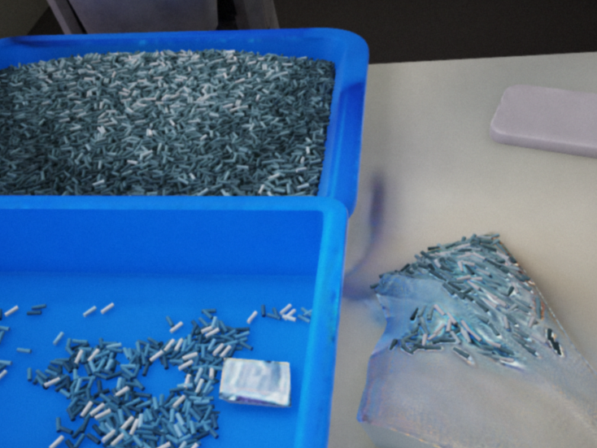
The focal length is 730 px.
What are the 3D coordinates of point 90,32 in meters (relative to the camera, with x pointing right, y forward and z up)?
(-0.224, 0.785, 0.207)

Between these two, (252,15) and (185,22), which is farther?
(252,15)

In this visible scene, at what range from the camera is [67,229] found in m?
0.457

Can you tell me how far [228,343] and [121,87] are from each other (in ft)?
1.019

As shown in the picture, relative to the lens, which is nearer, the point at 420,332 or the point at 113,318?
the point at 420,332

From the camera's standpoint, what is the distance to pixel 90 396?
39.8 cm

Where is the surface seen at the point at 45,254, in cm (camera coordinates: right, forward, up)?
(-16.5, 47.2, -2.0)

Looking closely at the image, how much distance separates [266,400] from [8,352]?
164mm

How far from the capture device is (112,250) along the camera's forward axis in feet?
1.522

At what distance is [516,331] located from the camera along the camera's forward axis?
395 millimetres

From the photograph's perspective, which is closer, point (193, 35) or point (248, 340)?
point (248, 340)

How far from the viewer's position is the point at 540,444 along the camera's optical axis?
337 mm

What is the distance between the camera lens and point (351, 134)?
0.537 m

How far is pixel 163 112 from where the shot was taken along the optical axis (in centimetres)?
59.8

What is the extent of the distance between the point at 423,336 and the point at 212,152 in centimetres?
23.9

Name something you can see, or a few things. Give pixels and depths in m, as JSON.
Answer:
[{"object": "small packet", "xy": [259, 380], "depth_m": 0.392}, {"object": "phone", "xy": [559, 119], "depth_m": 0.564}]

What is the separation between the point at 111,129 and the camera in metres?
0.582

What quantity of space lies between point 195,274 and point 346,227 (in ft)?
0.370
